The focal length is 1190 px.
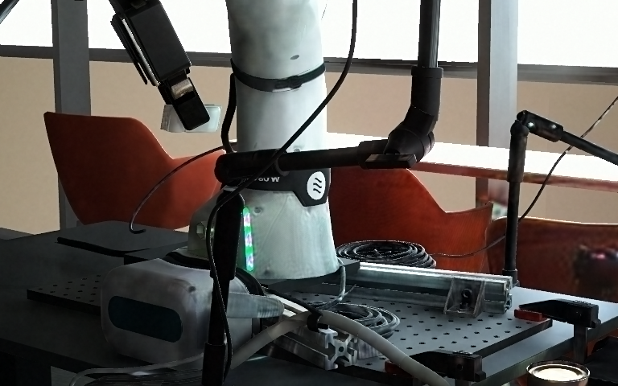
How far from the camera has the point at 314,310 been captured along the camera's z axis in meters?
1.203

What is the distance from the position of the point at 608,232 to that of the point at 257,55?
131.8 cm

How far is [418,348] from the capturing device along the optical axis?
4.245ft

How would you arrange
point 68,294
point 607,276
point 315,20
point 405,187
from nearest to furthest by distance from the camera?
1. point 315,20
2. point 68,294
3. point 607,276
4. point 405,187

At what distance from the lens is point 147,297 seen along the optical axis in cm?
125.8

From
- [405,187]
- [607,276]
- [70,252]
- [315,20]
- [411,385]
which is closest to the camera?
[411,385]

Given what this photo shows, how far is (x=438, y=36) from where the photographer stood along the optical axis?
962mm

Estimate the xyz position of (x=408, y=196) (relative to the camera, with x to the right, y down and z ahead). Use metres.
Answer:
(0.243, 0.009, 2.898)

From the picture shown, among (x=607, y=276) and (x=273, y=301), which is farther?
(x=607, y=276)

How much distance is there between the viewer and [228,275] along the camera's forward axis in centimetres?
111.2

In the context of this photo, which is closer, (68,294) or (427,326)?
(427,326)

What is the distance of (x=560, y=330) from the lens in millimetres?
1407

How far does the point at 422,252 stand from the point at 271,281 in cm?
34.8

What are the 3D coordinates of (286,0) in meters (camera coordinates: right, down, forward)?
(-0.025, -0.212, 1.306)

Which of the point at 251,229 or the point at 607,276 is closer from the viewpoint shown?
the point at 251,229

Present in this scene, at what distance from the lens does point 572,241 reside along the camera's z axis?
2533 mm

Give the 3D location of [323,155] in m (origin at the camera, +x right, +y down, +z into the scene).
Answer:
(0.013, -0.033, 1.034)

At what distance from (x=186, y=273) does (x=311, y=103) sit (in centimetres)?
27.3

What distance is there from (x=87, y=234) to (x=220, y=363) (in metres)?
0.929

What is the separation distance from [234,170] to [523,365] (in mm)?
418

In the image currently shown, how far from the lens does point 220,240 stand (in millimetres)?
1107

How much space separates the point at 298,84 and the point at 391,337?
0.311m

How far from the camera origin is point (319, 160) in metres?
1.037
